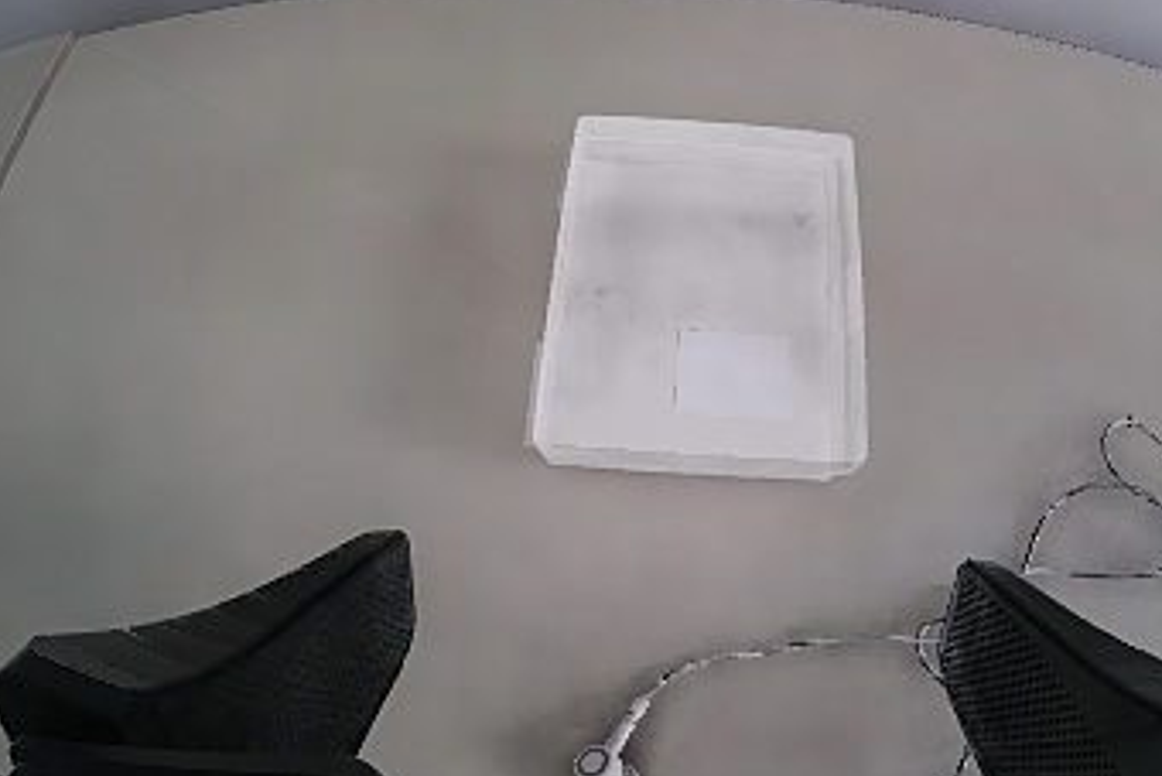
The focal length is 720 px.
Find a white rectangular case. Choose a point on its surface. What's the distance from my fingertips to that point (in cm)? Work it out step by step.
Where the fingertips would meet: at (680, 602), depth ≈ 11.8 cm
White rectangular case: at (685, 264), depth ≈ 20.2 cm
Ahead = object depth − fingertip depth = 20.2 − 11.8 = 8.4 cm
Right of the fingertips ≈ 0.1 cm
Down from the fingertips ≈ -6.8 cm
Total distance = √(ahead² + right² + down²) = √(8.4² + 0.1² + (-6.8)²) = 10.8 cm
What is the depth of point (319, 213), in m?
0.235
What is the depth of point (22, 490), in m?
0.193
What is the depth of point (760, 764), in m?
0.181
